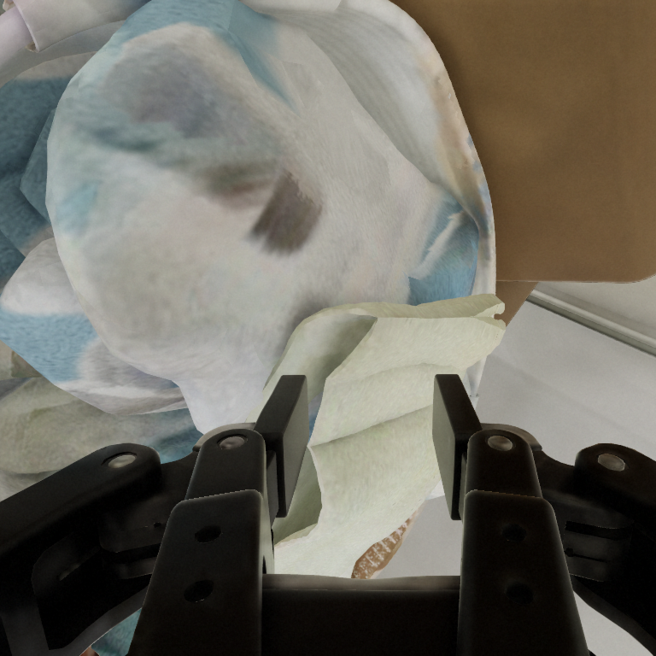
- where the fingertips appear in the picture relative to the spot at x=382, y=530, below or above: above
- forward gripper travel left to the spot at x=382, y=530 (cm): 8.9
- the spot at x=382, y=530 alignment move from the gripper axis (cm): right 0.6; down 12.2
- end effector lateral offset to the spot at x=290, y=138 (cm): left 2.7
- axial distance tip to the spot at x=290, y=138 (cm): 3.9
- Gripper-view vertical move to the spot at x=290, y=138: up
